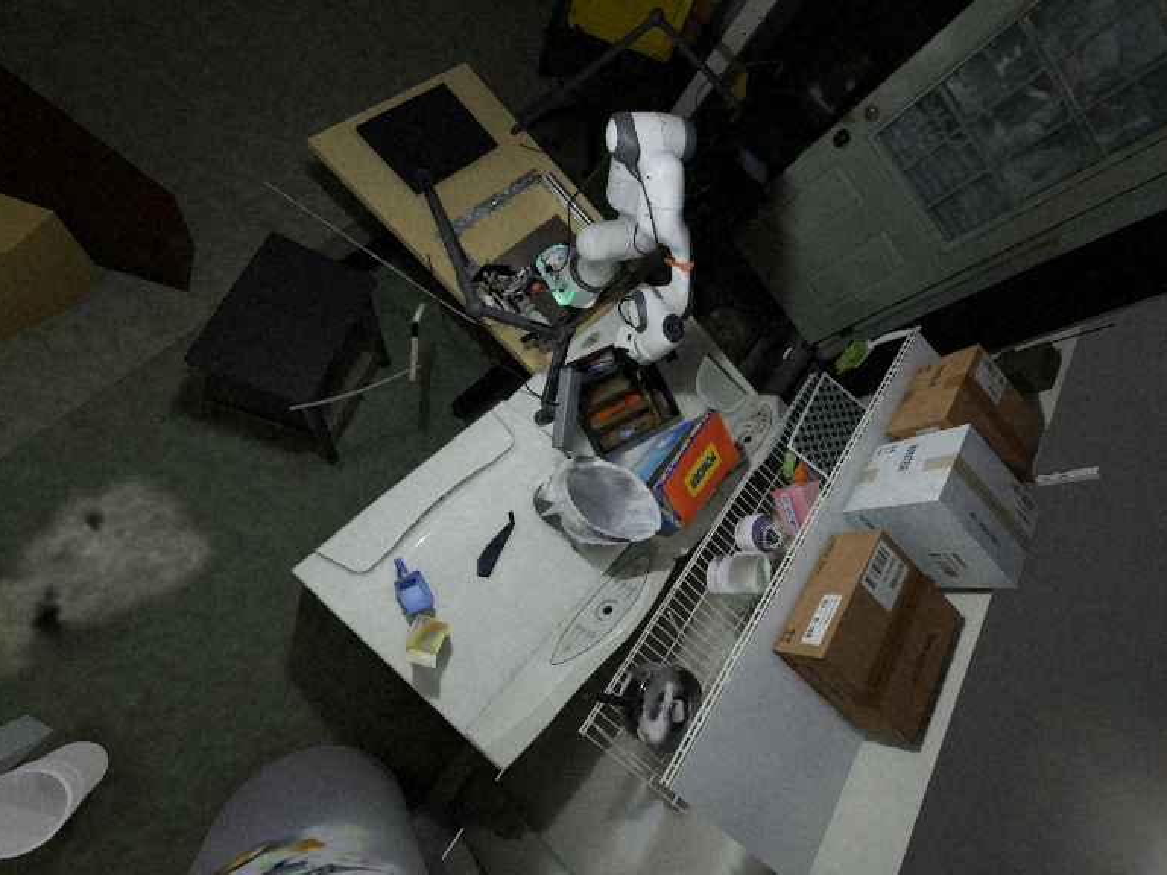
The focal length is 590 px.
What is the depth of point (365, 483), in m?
2.292
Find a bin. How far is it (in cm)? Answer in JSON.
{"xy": [608, 500], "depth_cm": 164.9}
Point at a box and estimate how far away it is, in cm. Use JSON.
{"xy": [976, 530], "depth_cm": 110.6}
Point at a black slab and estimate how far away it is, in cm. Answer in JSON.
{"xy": [429, 132], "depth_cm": 182.3}
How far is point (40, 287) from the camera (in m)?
1.797
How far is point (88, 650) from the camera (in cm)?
182.5
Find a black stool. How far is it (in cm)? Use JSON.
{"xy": [260, 319], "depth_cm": 161.2}
